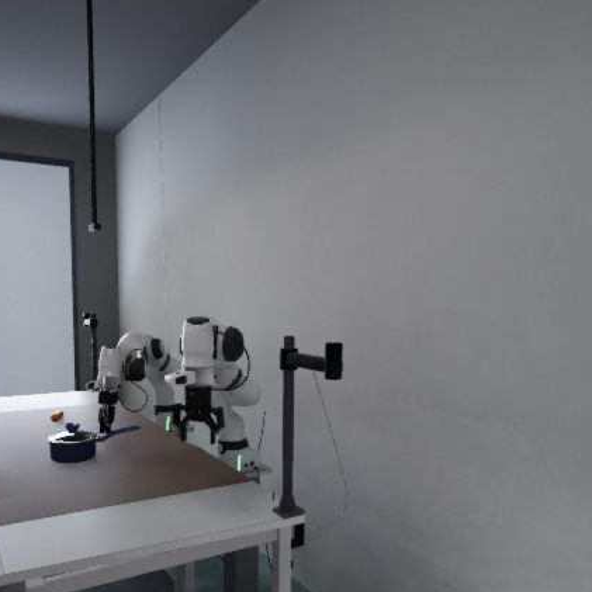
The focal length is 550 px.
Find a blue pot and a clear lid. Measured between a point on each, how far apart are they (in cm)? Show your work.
Blue pot: at (89, 446), depth ≈ 203.2 cm
Clear lid: at (76, 436), depth ≈ 202.7 cm
Difference in the image plane ≈ 5.9 cm
Depth difference = 203.2 - 202.7 = 0.5 cm
Distance = sqrt(difference in the image plane^2 + depth difference^2) = sqrt(5.9^2 + 0.5^2) = 5.9 cm
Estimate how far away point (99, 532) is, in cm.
142.6
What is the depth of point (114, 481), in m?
1.813
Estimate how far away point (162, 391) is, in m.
2.926
